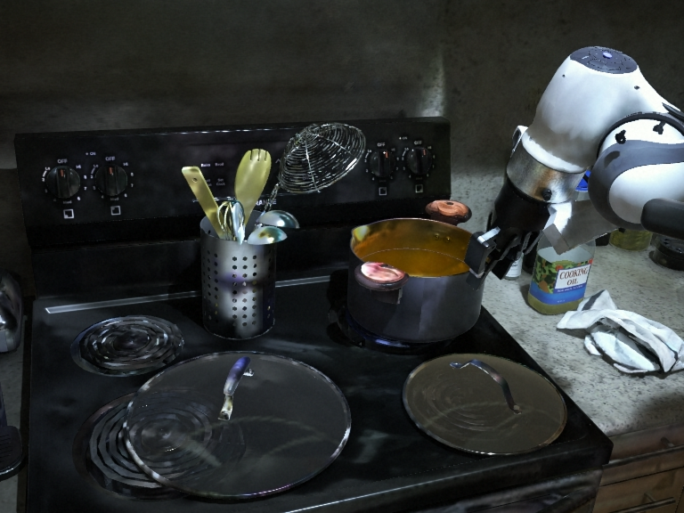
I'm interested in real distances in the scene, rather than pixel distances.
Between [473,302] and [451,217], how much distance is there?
0.624 feet

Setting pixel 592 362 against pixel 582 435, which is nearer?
pixel 582 435

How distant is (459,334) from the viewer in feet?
4.094

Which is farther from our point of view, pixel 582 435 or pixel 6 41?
pixel 6 41

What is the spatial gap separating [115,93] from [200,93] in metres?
0.145

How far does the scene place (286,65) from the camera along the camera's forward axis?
4.492 feet

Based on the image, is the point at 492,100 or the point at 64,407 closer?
the point at 64,407

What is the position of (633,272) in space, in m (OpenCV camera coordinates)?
(0.626, 0.033, 1.631)

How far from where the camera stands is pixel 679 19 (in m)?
1.596

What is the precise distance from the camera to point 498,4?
145.5 cm

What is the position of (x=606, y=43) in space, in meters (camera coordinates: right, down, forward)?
(0.548, -0.442, 1.575)

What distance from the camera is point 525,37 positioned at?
4.940ft

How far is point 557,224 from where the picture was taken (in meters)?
0.879

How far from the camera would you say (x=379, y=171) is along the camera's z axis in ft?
4.515

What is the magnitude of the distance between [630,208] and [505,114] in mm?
823

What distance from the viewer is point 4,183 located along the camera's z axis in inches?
51.11

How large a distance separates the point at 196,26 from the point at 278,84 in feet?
0.584
